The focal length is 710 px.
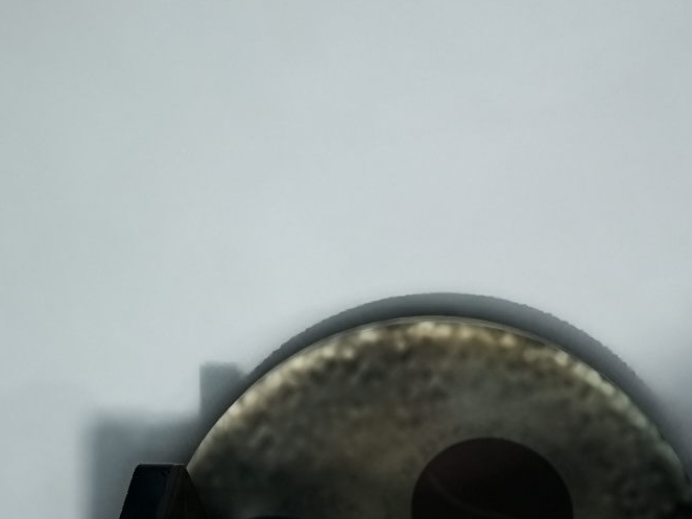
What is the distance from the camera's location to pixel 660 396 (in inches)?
5.00

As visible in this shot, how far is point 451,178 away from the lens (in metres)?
0.128

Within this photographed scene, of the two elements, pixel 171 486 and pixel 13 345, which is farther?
pixel 13 345

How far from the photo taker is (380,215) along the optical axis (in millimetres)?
130

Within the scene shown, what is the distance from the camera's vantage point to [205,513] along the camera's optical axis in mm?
126

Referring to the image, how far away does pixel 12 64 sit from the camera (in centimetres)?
13.6

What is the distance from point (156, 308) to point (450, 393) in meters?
0.057

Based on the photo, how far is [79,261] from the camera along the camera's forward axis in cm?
13.7

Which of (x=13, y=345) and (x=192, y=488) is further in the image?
(x=13, y=345)

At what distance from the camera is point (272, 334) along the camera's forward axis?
13.4 cm

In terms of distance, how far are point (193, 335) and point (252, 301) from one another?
13 mm

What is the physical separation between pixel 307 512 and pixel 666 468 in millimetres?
63

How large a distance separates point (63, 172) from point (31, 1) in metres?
0.031

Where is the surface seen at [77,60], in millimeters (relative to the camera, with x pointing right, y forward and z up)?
(-48, 134, 36)

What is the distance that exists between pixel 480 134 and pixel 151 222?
0.205 feet

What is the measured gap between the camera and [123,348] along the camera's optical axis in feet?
0.452

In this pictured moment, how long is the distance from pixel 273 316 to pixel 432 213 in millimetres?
35

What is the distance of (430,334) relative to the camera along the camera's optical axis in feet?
0.395

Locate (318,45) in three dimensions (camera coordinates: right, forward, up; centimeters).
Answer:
(-0.5, 12.9, 3.8)

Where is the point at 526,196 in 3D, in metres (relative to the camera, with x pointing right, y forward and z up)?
(0.033, 0.127, 0.011)
